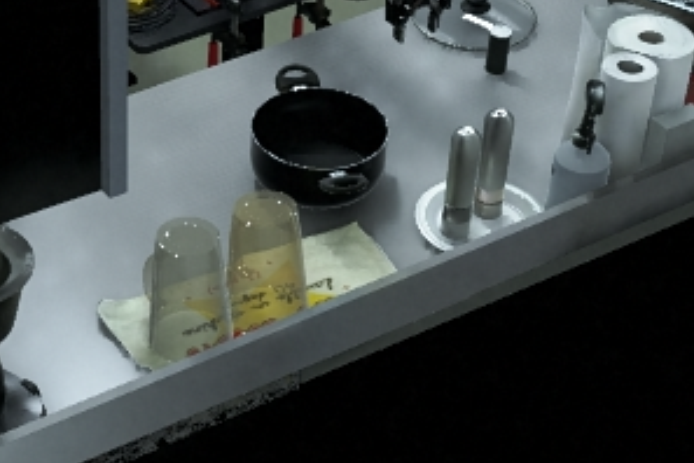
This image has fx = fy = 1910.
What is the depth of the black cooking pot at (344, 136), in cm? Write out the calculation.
Actual size ≈ 25.5 cm
Edges: (256, 110), (378, 180)
Size in pixels = √((378 - 256)² + (180 - 110)²) = 141 px
Distance from the camera = focal length · actual size / size in pixels = 1910 · 25.5 / 141 = 345.4 cm
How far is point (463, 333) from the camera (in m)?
3.223
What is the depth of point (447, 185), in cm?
320.7
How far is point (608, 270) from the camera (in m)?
3.340
